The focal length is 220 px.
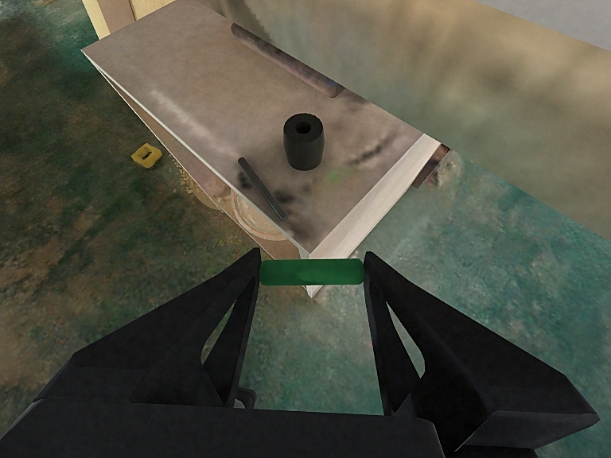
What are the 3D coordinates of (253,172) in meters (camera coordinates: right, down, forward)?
(-0.064, -0.069, 0.271)

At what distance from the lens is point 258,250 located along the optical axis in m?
0.112

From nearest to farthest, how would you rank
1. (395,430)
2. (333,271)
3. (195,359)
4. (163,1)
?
1. (395,430)
2. (195,359)
3. (333,271)
4. (163,1)

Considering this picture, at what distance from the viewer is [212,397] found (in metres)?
0.068

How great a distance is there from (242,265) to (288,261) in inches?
1.29

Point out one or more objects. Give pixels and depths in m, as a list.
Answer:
- green cylinder [349,270]: 0.114 m
- dark grey rod [271,202]: 0.255 m
- chuck [296,133]: 0.244 m
- yellow ring [157,152]: 1.076 m

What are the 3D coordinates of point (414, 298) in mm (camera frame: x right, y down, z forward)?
(34, 21, 68)

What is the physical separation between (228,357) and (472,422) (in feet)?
0.260

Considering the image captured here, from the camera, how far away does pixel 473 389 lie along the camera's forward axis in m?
0.042

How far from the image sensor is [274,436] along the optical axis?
1.37 inches

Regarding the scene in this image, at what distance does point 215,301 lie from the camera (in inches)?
2.59

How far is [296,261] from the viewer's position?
0.117 meters

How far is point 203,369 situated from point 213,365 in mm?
31

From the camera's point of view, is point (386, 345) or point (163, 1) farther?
point (163, 1)

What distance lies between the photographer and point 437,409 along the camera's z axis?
53 millimetres

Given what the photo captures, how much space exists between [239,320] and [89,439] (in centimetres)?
6.2

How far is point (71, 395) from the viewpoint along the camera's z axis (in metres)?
0.038

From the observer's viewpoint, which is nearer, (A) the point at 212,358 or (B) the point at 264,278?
(A) the point at 212,358
